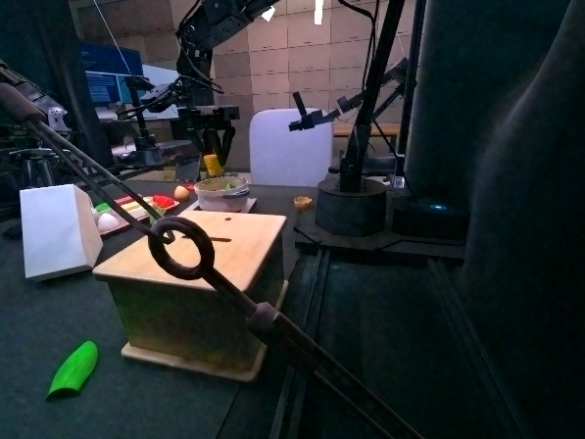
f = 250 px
* **camera range to the green leaf at (70, 379):** 23.8 cm
* **camera range gap the spot at (355, 317) over the spot at (582, 117):** 16.4 cm
* **the spot at (171, 356) z-depth:** 25.8 cm
* **closer to camera (the spot at (574, 359) vs the spot at (383, 188)):** The spot at (574, 359)
* **the spot at (370, 363) distance from lens:** 26.3 cm
* **the spot at (528, 233) observed depth:** 19.5 cm
* **line length the green leaf at (70, 379) to the spot at (574, 359):** 39.4 cm
